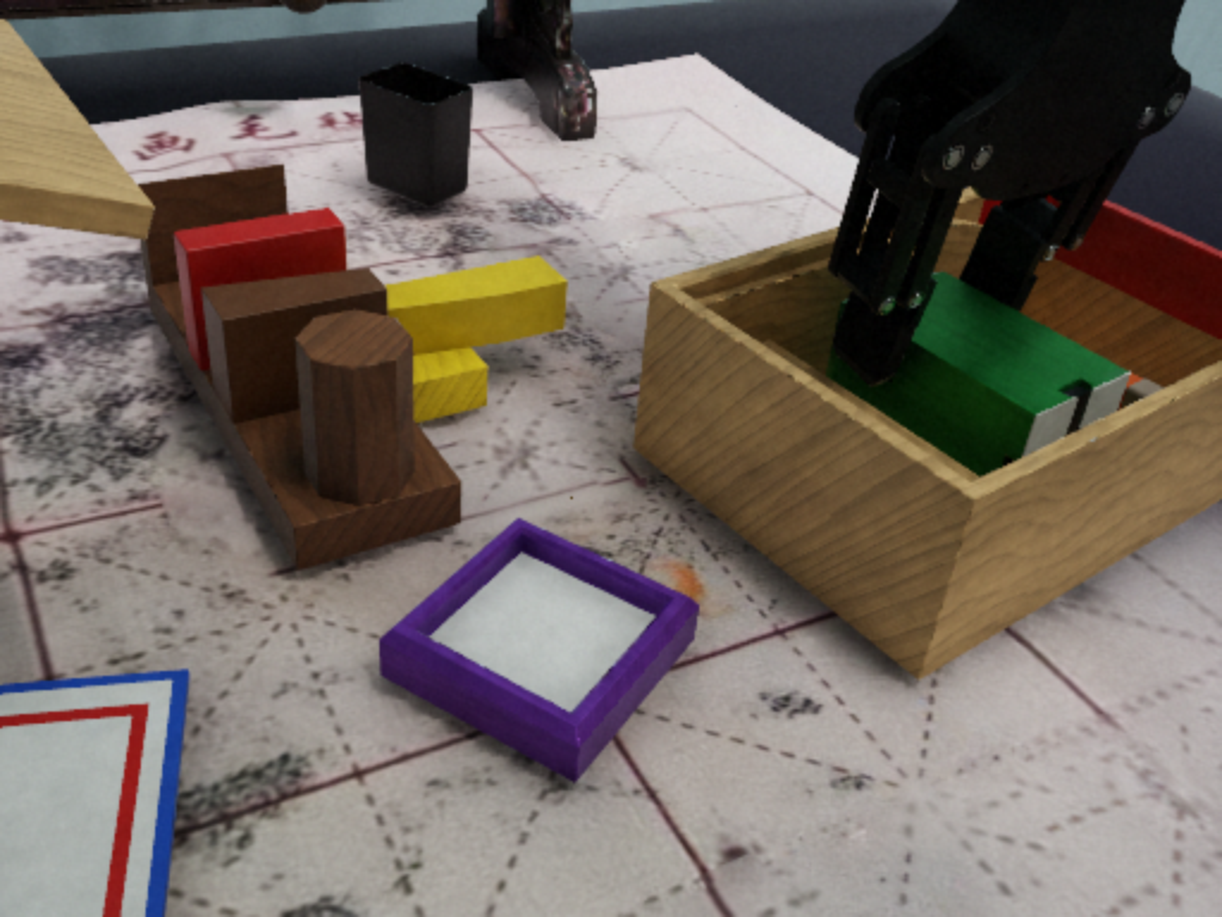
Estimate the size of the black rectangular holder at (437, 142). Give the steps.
Actual size ~ 5.0 cm
Opposite edges: (415, 66), (415, 202)
Apparent size = 202 - 66 = 136 px
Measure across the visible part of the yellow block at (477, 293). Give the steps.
Actual size ~ 2.2 cm
Opposite edges: (472, 267), (487, 343)
Apparent size = sqrt((487 - 472)**2 + (343 - 267)**2) = 77 px
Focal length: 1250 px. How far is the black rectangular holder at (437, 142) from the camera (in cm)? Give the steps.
Distance from the camera = focal length * actual size / apparent size = 1250 * 5.0 / 136 = 46.0 cm
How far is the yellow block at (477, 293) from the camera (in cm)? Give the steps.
Distance from the camera = focal length * actual size / apparent size = 1250 * 2.2 / 77 = 35.7 cm
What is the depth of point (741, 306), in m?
0.33
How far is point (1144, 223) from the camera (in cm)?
36.6
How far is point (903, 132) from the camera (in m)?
0.28
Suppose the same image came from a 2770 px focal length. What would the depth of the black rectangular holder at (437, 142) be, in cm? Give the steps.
Distance from the camera = focal length * actual size / apparent size = 2770 * 5.0 / 136 = 101.8 cm
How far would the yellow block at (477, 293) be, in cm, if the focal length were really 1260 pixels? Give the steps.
Distance from the camera = focal length * actual size / apparent size = 1260 * 2.2 / 77 = 36.0 cm
